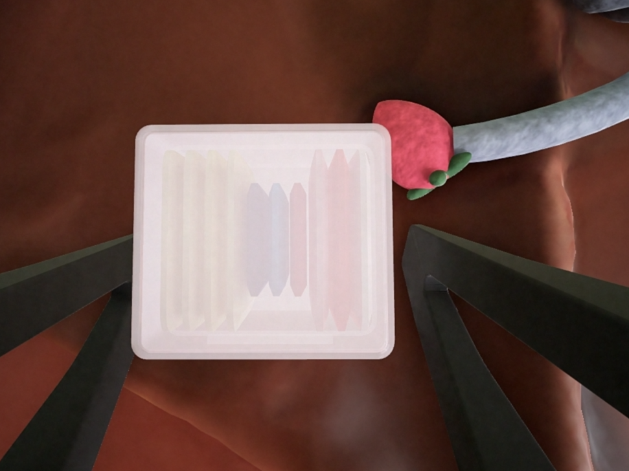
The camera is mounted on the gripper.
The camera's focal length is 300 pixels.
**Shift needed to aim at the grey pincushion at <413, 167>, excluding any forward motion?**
right by 0.04 meters, then up by 0.02 meters

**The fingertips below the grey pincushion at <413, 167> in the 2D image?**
yes

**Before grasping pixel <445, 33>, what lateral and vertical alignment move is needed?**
right by 0.05 meters, then up by 0.05 meters

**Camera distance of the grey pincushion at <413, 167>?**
~0.08 meters

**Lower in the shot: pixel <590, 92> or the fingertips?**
the fingertips

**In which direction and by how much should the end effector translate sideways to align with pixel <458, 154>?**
right by 0.05 meters

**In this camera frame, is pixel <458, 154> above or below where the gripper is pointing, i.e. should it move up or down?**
up

